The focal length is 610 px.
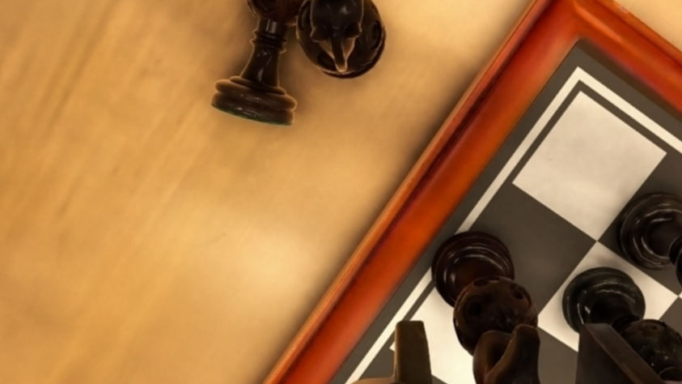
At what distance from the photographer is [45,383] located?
27.0cm

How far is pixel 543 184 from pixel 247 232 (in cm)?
11.8

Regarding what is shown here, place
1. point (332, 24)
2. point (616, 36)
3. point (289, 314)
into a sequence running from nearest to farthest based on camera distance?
point (332, 24), point (616, 36), point (289, 314)

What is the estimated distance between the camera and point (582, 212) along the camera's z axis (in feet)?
0.73

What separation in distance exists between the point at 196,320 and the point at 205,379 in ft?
0.09

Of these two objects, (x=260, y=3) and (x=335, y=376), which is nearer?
(x=260, y=3)

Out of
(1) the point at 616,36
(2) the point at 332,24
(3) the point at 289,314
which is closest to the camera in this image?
(2) the point at 332,24

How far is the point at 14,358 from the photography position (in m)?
0.27

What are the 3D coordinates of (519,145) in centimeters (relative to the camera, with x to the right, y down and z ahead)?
(6.4, -1.7, 21.8)

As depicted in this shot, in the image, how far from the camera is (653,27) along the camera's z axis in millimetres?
226

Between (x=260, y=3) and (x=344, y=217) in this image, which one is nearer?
(x=260, y=3)

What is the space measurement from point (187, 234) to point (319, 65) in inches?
4.10

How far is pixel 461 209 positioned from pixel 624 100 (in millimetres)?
69

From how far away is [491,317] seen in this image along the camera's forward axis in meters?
0.17

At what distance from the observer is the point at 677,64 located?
212 mm

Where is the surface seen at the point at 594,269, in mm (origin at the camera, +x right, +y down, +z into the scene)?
(95, 29, 224)

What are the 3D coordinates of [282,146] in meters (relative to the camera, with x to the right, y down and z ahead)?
(-0.023, -0.018, 0.243)

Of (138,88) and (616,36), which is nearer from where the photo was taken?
(616,36)

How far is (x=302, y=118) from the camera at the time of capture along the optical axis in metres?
0.24

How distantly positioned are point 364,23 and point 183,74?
9.2cm

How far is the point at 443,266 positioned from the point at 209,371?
0.12 meters

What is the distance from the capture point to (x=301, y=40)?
18.2 cm

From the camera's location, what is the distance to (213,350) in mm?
263
